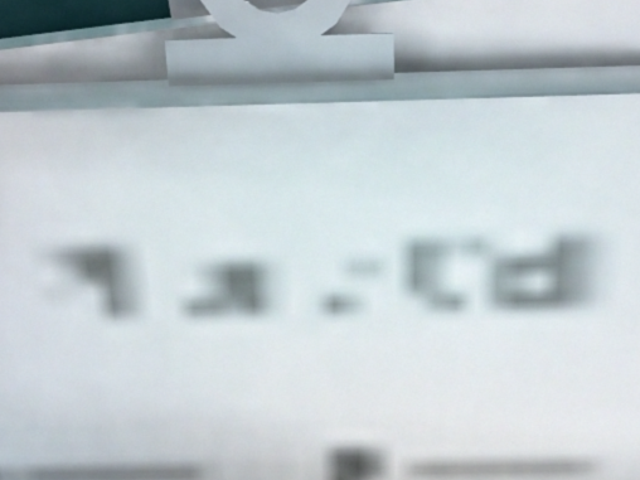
### distance from camera to the surface at (605,287)?
[A] 6.6 centimeters
[B] 15.8 centimeters
[C] 10.2 centimeters
A

### what is distance of the surface at (566,258) to the camera
[A] 14.1 centimeters
[B] 6.5 centimeters
[C] 30.6 centimeters
B

### Camera-to-surface at (173,122) range?
[A] 6.2 centimeters
[B] 19.6 centimeters
[C] 11.0 centimeters
A

### Tell me the distance from the camera to the surface at (218,279).
[A] 6.6 centimeters
[B] 3.5 centimeters
A

### Camera distance of the surface at (290,295)?
[A] 6.6 centimeters
[B] 13.9 centimeters
A

